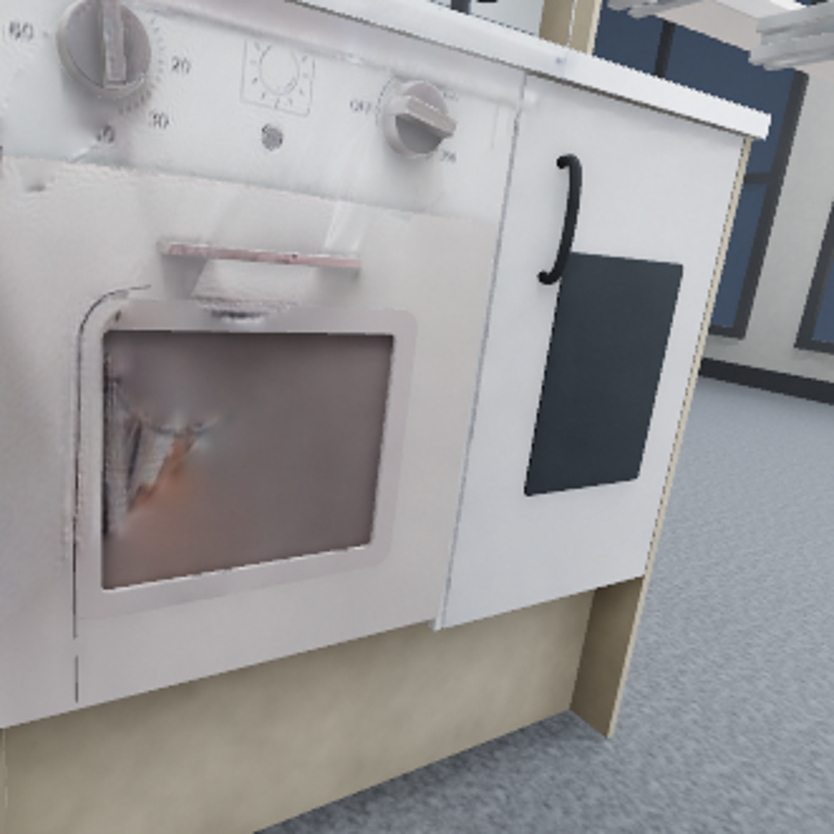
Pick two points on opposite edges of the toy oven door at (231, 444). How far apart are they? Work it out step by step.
True size ≈ 31.0 cm
Opposite edges: (220, 181), (242, 667)
Size in pixels = √((242 − 220)² + (667 − 181)²) = 486 px
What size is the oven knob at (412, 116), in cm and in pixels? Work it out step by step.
True size ≈ 4.3 cm
Opposite edges: (395, 86), (433, 150)
Size in pixels = √((433 − 395)² + (150 − 86)²) = 74 px
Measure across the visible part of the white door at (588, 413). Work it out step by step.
True size ≈ 41.8 cm
Opposite edges: (561, 596), (634, 106)
Size in pixels = √((634 − 561)² + (596 − 106)²) = 495 px
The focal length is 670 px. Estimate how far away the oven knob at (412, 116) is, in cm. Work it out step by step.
Distance = focal length × true size ÷ size in pixels = 670 × 4.3 ÷ 74 = 38.9 cm
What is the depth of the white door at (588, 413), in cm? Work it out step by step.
Distance = focal length × true size ÷ size in pixels = 670 × 41.8 ÷ 495 = 56.6 cm
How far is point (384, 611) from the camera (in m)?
0.510
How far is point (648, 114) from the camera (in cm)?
51.4
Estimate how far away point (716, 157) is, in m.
0.568
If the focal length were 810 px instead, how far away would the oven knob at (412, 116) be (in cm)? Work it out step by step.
Distance = focal length × true size ÷ size in pixels = 810 × 4.3 ÷ 74 = 47.1 cm
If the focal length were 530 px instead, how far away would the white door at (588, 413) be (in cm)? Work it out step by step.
Distance = focal length × true size ÷ size in pixels = 530 × 41.8 ÷ 495 = 44.8 cm
